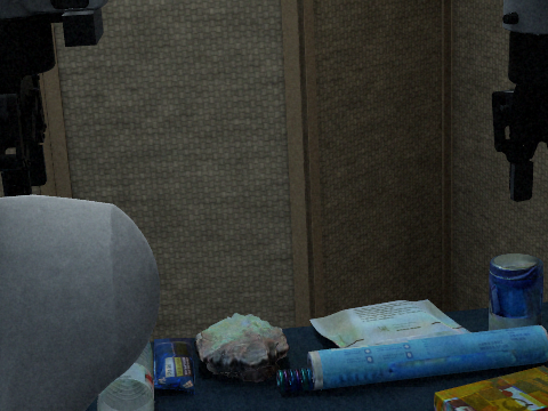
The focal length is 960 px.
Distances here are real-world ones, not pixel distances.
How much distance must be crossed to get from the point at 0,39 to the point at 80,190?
1.033 metres

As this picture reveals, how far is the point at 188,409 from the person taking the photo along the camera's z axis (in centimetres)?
113.6

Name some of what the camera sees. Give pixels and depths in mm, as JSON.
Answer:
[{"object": "light blue tube", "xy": [380, 357], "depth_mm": 1154}, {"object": "blue snack packet", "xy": [169, 375], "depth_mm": 1194}]

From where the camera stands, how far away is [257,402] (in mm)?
1143

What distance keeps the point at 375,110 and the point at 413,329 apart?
0.758m

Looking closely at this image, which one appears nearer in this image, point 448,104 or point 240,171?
point 240,171

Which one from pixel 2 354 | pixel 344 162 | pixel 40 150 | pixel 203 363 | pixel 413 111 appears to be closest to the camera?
pixel 2 354

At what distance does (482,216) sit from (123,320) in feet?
5.331

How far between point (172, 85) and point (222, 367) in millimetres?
705

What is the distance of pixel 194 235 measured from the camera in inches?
71.61

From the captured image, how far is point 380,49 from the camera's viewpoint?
6.227 feet

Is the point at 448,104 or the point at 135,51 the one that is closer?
the point at 135,51

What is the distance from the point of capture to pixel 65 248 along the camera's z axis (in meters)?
0.491

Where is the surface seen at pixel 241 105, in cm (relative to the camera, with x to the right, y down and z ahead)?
(-5.9, -18.1, 174.8)

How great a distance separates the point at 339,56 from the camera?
5.914 ft

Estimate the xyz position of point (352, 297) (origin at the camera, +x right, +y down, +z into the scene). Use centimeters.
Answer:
(15.8, 18.6, 194.6)

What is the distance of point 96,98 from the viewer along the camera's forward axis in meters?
1.754

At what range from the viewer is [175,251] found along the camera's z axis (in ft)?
6.000
